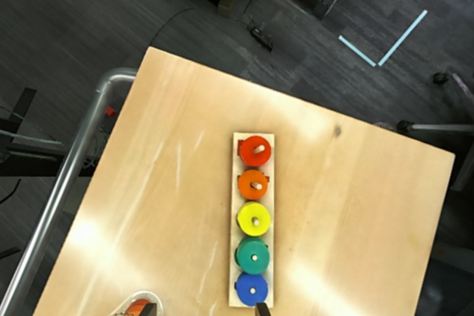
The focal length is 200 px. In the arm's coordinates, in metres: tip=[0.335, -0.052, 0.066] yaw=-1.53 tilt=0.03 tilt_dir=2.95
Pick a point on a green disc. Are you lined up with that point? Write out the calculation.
Green disc: at (255, 247)
Where the gripper would land: (214, 240)
Gap right in the image: about 0.048 m
Gap up in the image: about 0.003 m
Image right, in the arm's axes = (cos(yaw), sin(yaw)) = (cos(-1.53), sin(-1.53)) = (0.041, -0.999)
Image up, in the arm's axes = (-sin(yaw), cos(yaw)) = (0.999, 0.041)
Move = gap right * image right + gap up * image up = 0.048 * (0.041, -0.999) + 0.003 * (0.999, 0.041) = (0.005, -0.048) m
New position = tip + move = (0.335, -0.052) + (0.005, -0.048) = (0.340, -0.100) m
Distance to move = sqrt(0.005^2 + (-0.048)^2) = 0.048 m
Lined up (within 0.02 m)? 0.048 >= 0.02, so no
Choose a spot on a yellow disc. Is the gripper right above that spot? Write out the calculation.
Yellow disc: at (250, 229)
Where the gripper would land: (214, 240)
Gap right in the image: about 0.043 m
Gap up in the image: about 0.023 m
Image right, in the arm's axes = (cos(yaw), sin(yaw)) = (cos(-1.53), sin(-1.53)) = (0.041, -0.999)
Image up, in the arm's axes = (-sin(yaw), cos(yaw)) = (0.999, 0.041)
Move = gap right * image right + gap up * image up = 0.043 * (0.041, -0.999) + 0.023 * (0.999, 0.041) = (0.025, -0.042) m
New position = tip + move = (0.335, -0.052) + (0.025, -0.042) = (0.360, -0.094) m
Distance to move = sqrt(0.025^2 + (-0.042)^2) = 0.049 m
Lined up (within 0.02 m)? 0.049 >= 0.02, so no
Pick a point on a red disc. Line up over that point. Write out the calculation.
Red disc: at (250, 159)
Where the gripper would land: (214, 240)
Gap right in the image: about 0.044 m
Gap up in the image: about 0.103 m
Image right, in the arm's axes = (cos(yaw), sin(yaw)) = (cos(-1.53), sin(-1.53)) = (0.041, -0.999)
Image up, in the arm's axes = (-sin(yaw), cos(yaw)) = (0.999, 0.041)
Move = gap right * image right + gap up * image up = 0.044 * (0.041, -0.999) + 0.103 * (0.999, 0.041) = (0.105, -0.040) m
New position = tip + move = (0.335, -0.052) + (0.105, -0.040) = (0.440, -0.092) m
Distance to move = sqrt(0.105^2 + (-0.040)^2) = 0.112 m
Already lined up (within 0.02 m)? 0.112 >= 0.02, so no
